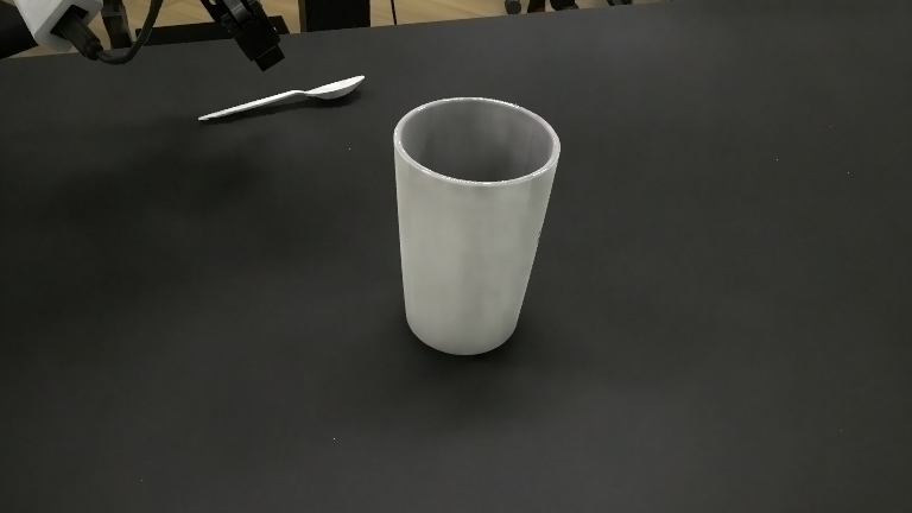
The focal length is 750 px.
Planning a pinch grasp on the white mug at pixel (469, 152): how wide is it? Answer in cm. 8 centimeters
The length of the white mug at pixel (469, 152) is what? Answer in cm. 14 centimeters
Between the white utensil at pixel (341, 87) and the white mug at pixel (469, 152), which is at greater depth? the white utensil
